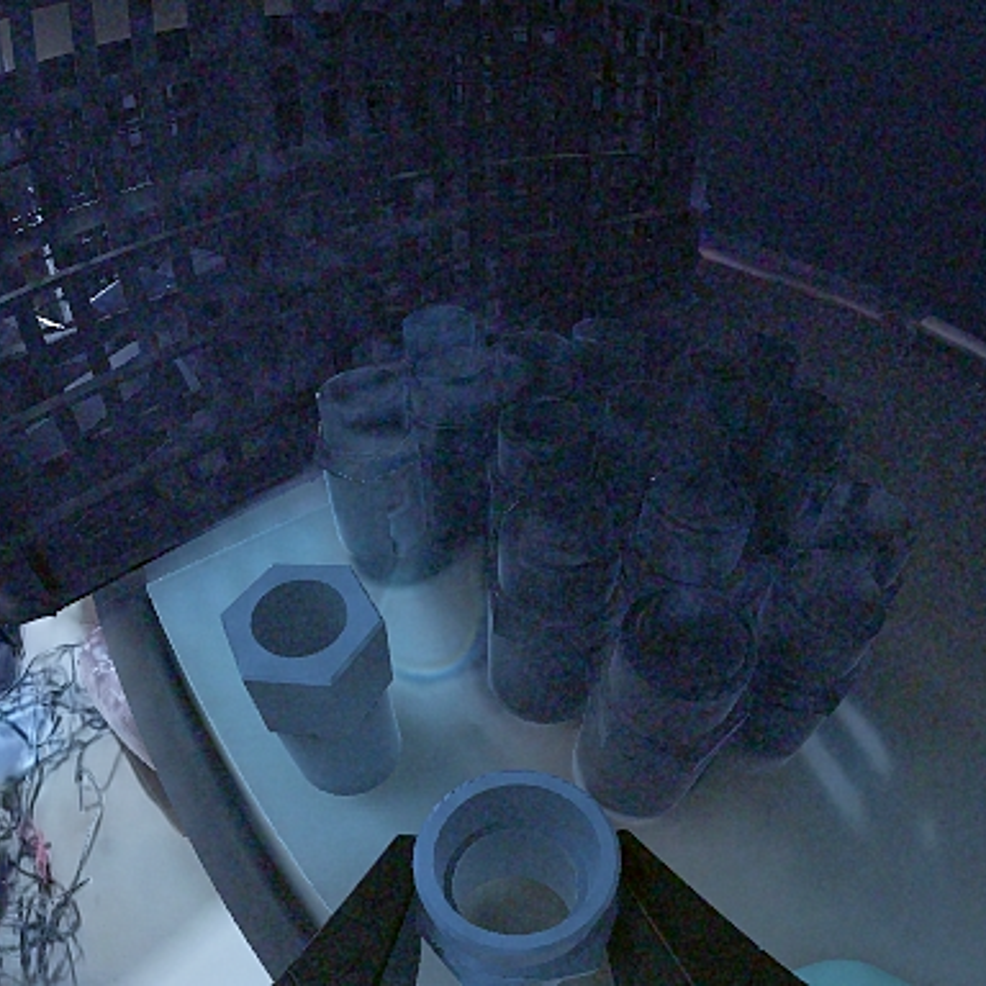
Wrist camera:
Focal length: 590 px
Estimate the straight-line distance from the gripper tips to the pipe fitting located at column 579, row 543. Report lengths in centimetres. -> 7.3 cm, roughly.
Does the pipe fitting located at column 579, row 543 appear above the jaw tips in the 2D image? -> Yes.
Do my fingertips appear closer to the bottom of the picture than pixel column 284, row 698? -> Yes.
